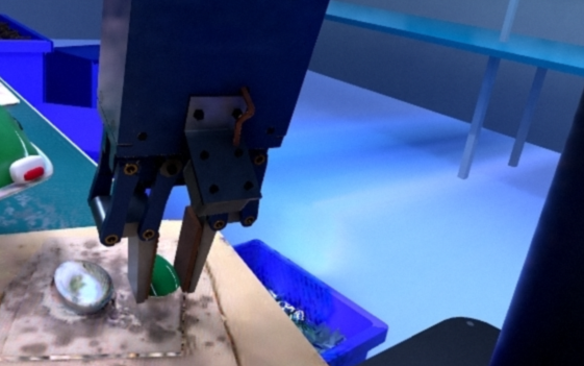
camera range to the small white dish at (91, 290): 13 inches
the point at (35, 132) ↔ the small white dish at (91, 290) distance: 15 inches
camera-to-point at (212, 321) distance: 13 inches
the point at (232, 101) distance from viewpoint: 9 inches
